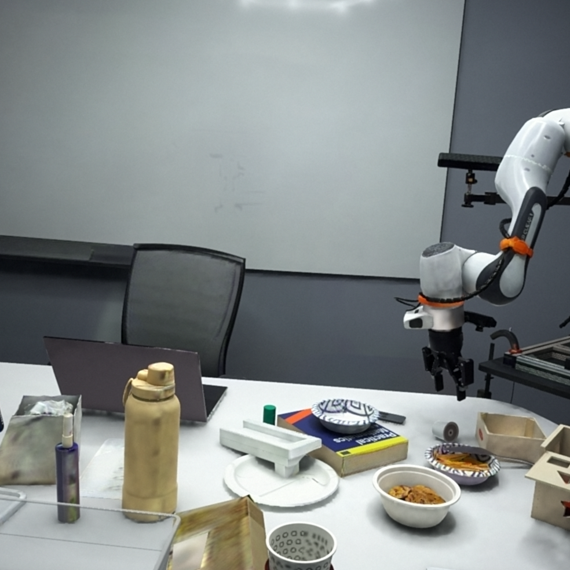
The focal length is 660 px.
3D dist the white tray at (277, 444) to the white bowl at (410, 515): 1 ft
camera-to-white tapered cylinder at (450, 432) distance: 5 ft
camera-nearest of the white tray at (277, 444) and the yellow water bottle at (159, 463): the yellow water bottle
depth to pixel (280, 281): 9 ft
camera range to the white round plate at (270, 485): 4 ft
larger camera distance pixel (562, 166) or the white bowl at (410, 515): pixel (562, 166)
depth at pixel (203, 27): 9 ft
